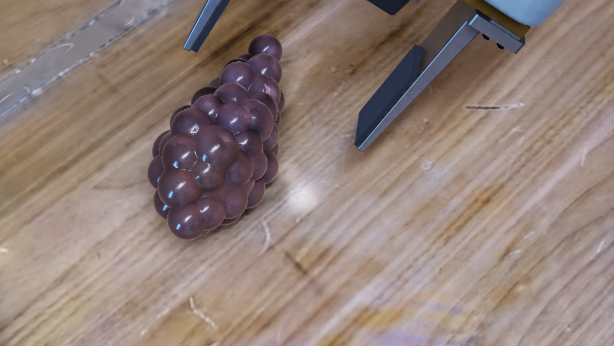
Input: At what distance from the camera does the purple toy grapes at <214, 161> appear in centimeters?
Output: 46.2
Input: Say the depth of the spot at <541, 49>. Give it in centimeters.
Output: 60.5
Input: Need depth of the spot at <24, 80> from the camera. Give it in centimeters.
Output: 54.8
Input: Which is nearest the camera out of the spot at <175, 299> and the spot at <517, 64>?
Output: spot at <175, 299>
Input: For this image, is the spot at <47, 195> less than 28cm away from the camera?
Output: no
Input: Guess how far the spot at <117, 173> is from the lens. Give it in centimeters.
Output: 52.7
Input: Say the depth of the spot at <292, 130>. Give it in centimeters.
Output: 55.4
